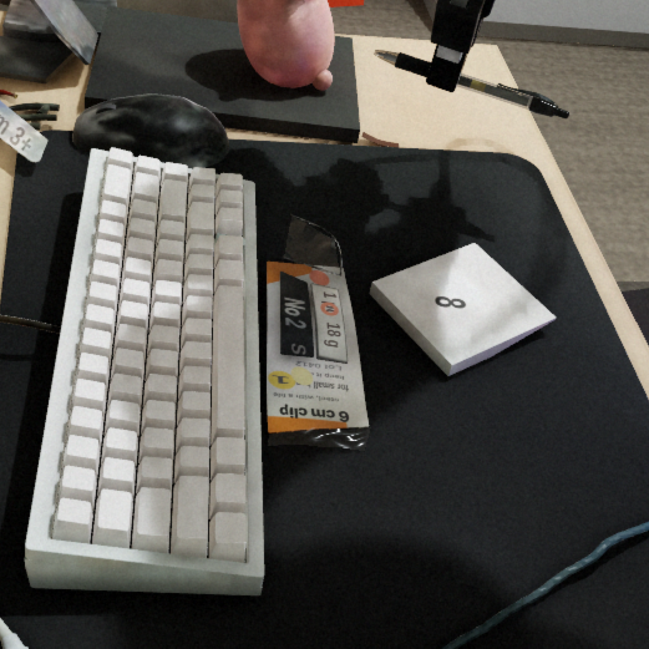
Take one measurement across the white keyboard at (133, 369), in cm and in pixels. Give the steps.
Real size ≈ 11.6 cm
Opposite edges: (54, 367), (258, 374)
Size in pixels = √((258 - 54)² + (374 - 367)²) = 204 px
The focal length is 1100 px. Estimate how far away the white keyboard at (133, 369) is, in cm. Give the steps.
Distance from the camera = focal length × real size / size in pixels = 1100 × 11.6 / 204 = 62.5 cm
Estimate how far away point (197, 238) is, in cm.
70.2
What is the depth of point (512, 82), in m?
0.99
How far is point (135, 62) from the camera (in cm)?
89.1
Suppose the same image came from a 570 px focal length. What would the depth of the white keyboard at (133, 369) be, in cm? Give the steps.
Distance from the camera = focal length × real size / size in pixels = 570 × 11.6 / 204 = 32.4 cm
